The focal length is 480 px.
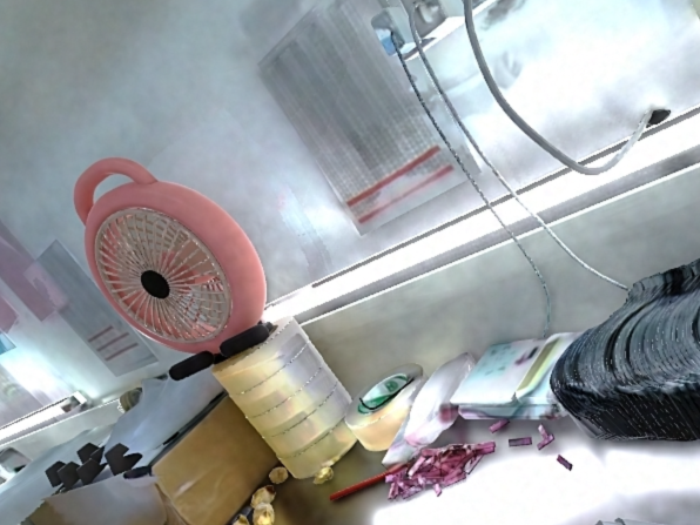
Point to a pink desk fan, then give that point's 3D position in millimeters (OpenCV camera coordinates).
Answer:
(133, 235), at (-252, -30, 698)

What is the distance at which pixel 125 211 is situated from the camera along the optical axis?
66.5cm

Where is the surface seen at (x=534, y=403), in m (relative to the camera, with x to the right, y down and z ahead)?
(0.197, 0.150, 0.467)

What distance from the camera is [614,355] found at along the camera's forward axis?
38.5 cm

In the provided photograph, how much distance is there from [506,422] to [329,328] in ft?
1.157

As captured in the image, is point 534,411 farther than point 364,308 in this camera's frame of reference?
No

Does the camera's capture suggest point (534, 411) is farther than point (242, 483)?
No

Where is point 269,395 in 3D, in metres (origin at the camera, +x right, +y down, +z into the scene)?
(-0.090, 0.176, 0.669)

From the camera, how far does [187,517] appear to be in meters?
0.663

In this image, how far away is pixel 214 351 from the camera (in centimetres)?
72.1

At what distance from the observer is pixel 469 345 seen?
0.653 m

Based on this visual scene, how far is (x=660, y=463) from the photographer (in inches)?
12.97

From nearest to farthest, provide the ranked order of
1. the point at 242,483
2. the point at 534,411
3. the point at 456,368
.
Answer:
the point at 534,411
the point at 456,368
the point at 242,483

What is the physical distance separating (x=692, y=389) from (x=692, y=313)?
111mm

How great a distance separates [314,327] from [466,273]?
0.978 ft

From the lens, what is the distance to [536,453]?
433mm

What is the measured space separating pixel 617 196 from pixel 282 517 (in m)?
0.567

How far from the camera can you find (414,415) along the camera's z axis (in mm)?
569
